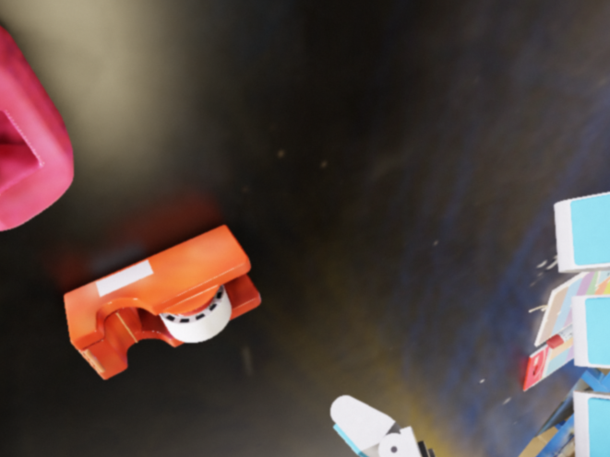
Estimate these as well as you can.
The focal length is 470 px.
Prompt: How far is point [255, 81] from where the picture was taken (centimetres)? Tell me briefly.
Response: Point [255, 81] sits 22.4 cm from the camera.

Prompt: What's the depth of point [568, 278] in this frame (centimetres)? Tell me briefly.
Response: The camera sees point [568, 278] at a depth of 56.6 cm.

Prompt: State how much farther from the camera point [216, 378] is than point [231, 154]. I need it in centimetres. Answer in a sentence.
Response: Along the depth axis, point [216, 378] lies beyond point [231, 154] by 10.3 cm.

Prompt: What's the camera's distance to point [241, 8] (centimetres)? Tell me briefly.
Response: Point [241, 8] has a depth from the camera of 20.3 cm.

Prompt: What's the camera depth reading for point [538, 22] (centimetres)? Tell me briefly.
Response: The depth of point [538, 22] is 29.1 cm.

Prompt: What's the z-distance of point [120, 174] from the camera (centimetres)? Tell me briefly.
Response: Point [120, 174] has a depth from the camera of 21.7 cm.

Prompt: What's the spatial distance between point [231, 154] and point [120, 174] (centimetres)? Answer in a sentence.
Response: Taking depth into account, point [231, 154] and point [120, 174] are 5.4 cm apart.

